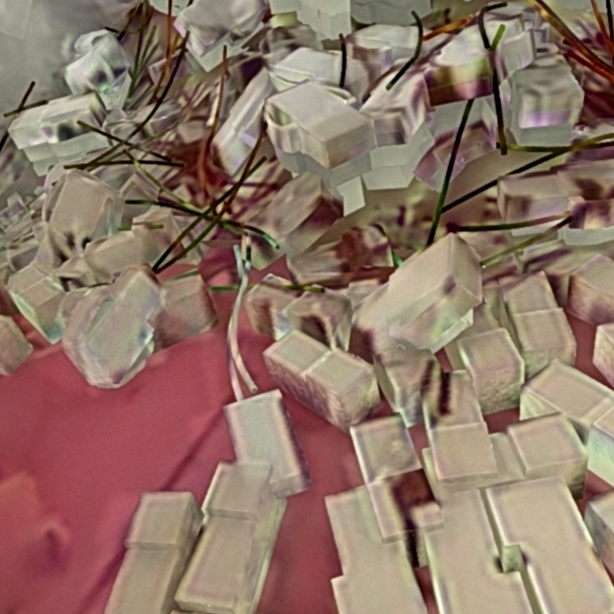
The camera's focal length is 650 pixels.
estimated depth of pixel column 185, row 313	15.4 cm
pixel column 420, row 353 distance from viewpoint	12.2 cm
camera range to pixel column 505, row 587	8.8 cm
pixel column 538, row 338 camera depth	11.9 cm
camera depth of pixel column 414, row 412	12.2 cm
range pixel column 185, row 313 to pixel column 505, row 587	9.5 cm
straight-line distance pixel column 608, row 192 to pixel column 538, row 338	3.6 cm
